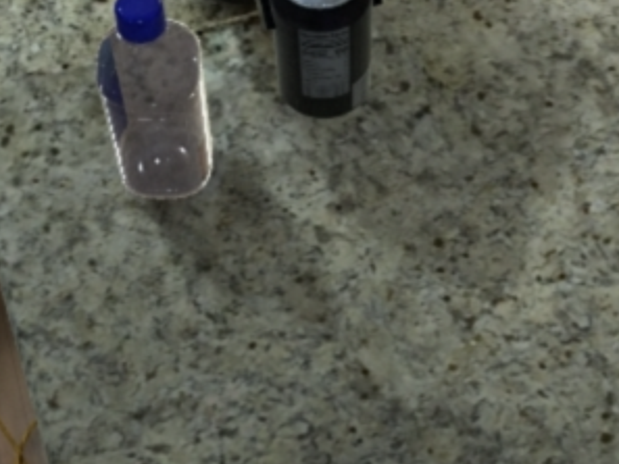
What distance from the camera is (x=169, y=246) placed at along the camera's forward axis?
0.85 m

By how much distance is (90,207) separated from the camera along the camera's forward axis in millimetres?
865

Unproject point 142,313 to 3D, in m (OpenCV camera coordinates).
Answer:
(-0.111, 0.054, 0.825)

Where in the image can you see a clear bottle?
(155, 88)

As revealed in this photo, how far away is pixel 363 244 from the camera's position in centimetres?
85.0

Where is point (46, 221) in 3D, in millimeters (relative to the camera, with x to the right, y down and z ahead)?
(-183, -8, 859)

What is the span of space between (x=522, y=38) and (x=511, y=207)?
0.506 feet

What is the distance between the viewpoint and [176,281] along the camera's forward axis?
83.6 centimetres

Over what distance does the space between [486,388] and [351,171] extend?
18.7 cm

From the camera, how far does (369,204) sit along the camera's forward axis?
866 mm

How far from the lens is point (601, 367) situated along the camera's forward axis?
0.81m

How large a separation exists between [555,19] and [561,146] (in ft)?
0.40

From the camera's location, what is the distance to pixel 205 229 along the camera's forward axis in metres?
0.86

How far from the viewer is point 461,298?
830mm
